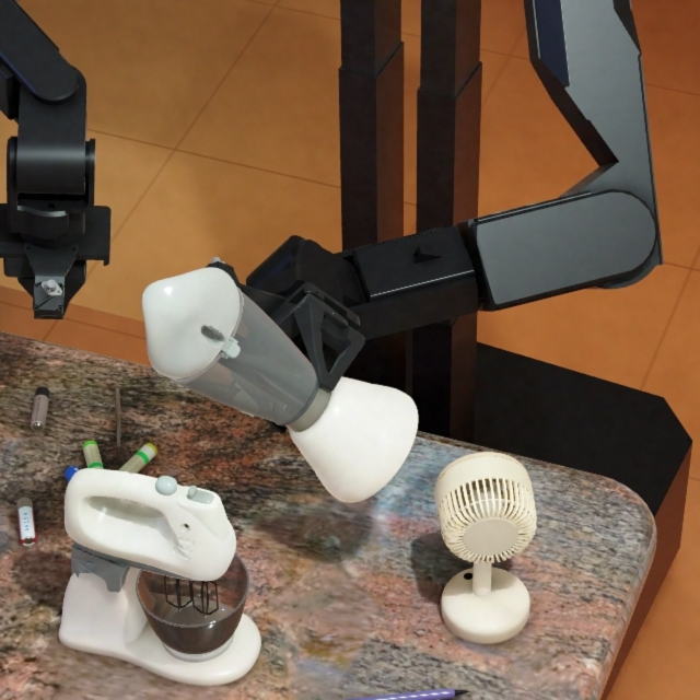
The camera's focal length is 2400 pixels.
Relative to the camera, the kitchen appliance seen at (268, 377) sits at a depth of 1.99 m.
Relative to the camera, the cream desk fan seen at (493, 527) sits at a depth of 2.03 m.
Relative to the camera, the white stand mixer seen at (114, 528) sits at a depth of 2.02 m.
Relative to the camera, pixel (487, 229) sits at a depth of 2.17 m.
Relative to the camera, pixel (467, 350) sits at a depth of 2.90 m.
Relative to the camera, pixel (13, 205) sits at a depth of 2.06 m.
